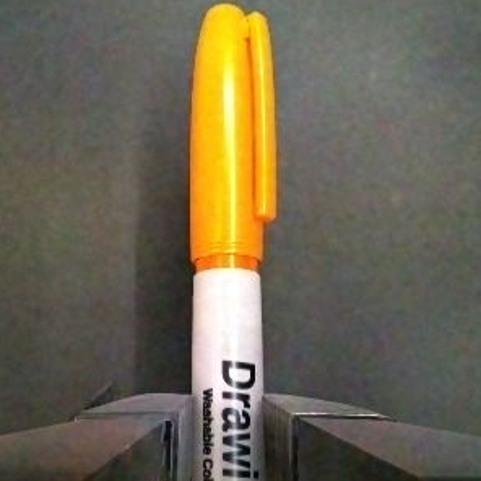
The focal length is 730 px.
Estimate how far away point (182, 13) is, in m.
0.186
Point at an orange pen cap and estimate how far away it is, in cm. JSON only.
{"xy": [234, 199], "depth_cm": 12.6}
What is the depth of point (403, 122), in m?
0.179
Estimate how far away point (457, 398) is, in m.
0.163
